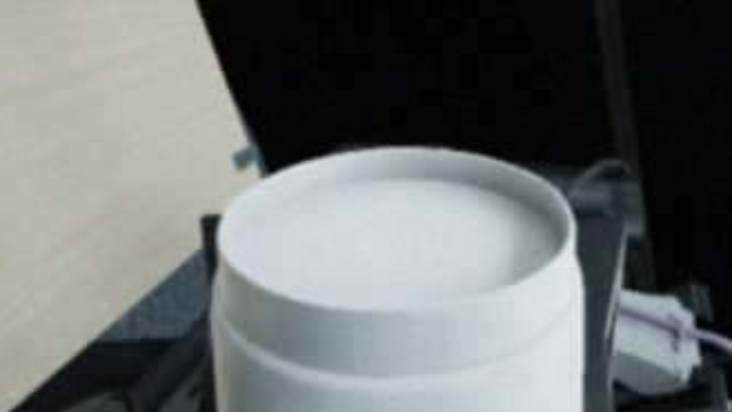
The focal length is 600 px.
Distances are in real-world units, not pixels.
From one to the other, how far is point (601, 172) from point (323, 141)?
167.6 centimetres

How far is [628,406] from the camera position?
445 millimetres

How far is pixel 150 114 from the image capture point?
572mm

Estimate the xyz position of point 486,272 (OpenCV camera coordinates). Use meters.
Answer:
(0.020, 0.011, 0.095)

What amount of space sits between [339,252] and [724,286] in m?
1.951

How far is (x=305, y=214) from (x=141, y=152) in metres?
0.480

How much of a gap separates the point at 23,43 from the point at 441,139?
1430 millimetres

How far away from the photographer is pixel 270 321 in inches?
3.28

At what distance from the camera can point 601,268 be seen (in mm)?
154

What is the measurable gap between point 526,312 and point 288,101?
5.975ft

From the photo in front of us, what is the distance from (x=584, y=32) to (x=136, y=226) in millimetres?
1343

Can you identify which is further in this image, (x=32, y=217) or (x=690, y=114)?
(x=690, y=114)

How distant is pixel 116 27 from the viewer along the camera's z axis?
1.793 feet

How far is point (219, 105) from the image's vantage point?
66.0cm

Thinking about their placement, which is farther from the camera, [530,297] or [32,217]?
[32,217]

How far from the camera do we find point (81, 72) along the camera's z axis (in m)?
0.510

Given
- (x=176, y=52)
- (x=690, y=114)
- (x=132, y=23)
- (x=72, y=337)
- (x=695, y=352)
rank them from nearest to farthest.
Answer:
1. (x=695, y=352)
2. (x=72, y=337)
3. (x=132, y=23)
4. (x=176, y=52)
5. (x=690, y=114)

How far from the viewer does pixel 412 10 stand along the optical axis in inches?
65.50

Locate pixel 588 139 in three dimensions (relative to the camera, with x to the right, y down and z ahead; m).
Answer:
(0.644, -0.192, 1.650)

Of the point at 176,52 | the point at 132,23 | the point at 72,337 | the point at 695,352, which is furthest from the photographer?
the point at 176,52

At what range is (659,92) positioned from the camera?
1.523m

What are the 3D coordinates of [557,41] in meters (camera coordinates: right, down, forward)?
(0.524, -0.450, 1.560)

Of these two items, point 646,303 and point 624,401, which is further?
point 624,401
